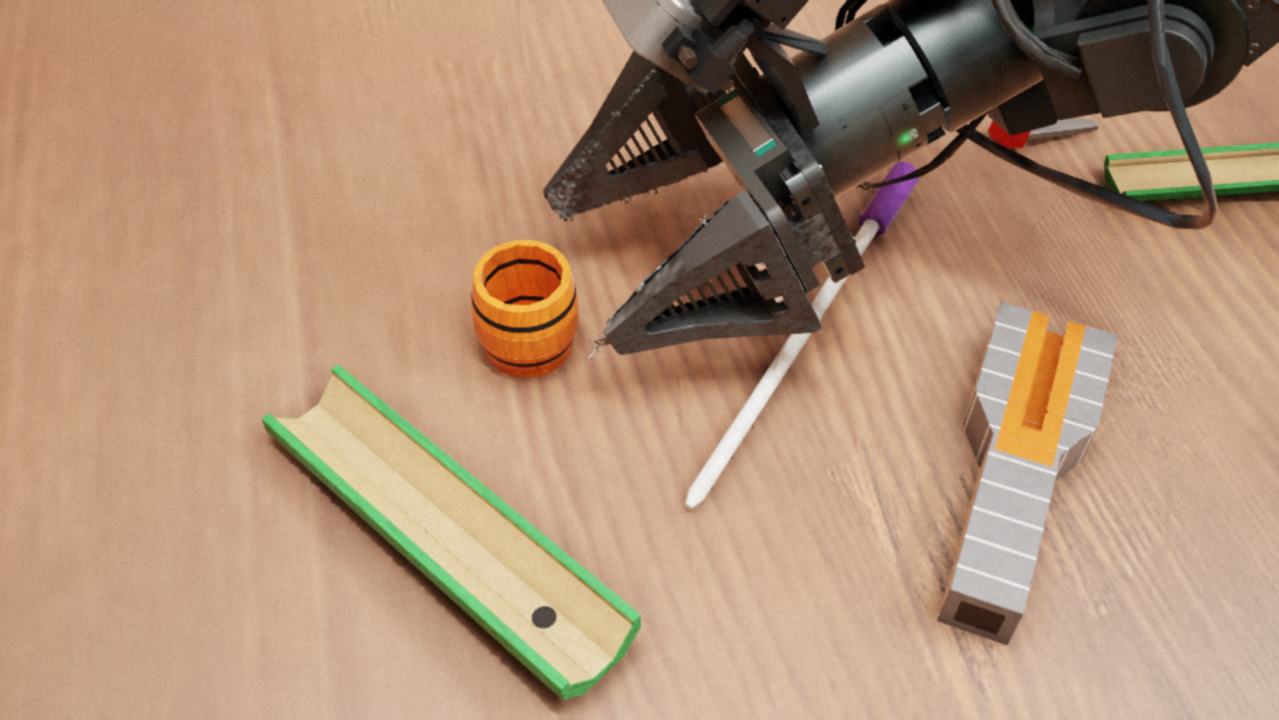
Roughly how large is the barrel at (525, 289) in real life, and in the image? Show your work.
Actual size ≈ 5.7 cm
Endpoints: (525, 240), (525, 377)
Size in pixels = 377 − 240 = 137 px
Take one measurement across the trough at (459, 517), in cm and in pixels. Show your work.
Actual size ≈ 3.9 cm
Endpoints: (416, 566), (487, 487)
Size in pixels = √((487 − 416)² + (566 − 487)²) = 106 px
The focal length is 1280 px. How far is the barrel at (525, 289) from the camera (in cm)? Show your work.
Distance = focal length × actual size ÷ size in pixels = 1280 × 5.7 ÷ 137 = 53.3 cm
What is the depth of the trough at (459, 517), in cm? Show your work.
Distance = focal length × actual size ÷ size in pixels = 1280 × 3.9 ÷ 106 = 47.1 cm
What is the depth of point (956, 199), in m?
0.61
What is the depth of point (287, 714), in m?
0.45
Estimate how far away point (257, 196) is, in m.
0.60
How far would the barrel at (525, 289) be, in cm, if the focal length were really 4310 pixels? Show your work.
Distance = focal length × actual size ÷ size in pixels = 4310 × 5.7 ÷ 137 = 179.3 cm
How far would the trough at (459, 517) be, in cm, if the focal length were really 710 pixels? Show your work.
Distance = focal length × actual size ÷ size in pixels = 710 × 3.9 ÷ 106 = 26.1 cm
